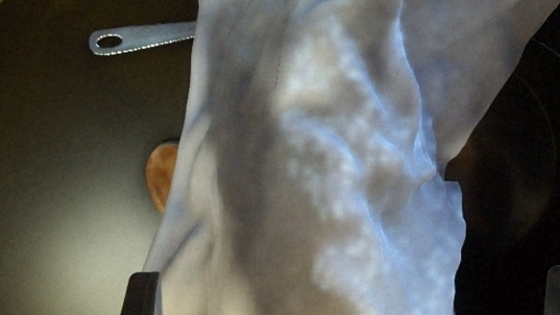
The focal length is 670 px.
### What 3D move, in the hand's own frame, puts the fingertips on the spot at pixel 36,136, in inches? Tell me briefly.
It's 6.2 inches left, 1.8 inches down and 12.5 inches forward.

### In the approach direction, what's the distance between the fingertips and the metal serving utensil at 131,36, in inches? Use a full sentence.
The approach-axis offset between the TCP and the metal serving utensil at 131,36 is 12.9 inches.

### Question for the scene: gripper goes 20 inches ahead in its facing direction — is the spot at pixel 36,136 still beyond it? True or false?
False.

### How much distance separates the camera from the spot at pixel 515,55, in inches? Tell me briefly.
The depth at the spot at pixel 515,55 is 11.8 inches.

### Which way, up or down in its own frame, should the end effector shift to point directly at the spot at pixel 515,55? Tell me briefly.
The gripper should go up.

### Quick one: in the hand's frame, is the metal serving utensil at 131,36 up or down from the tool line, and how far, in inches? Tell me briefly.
Move the gripper 1.0 inches up.

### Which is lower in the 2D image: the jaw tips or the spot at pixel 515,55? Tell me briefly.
The jaw tips are lower in the 2D image.

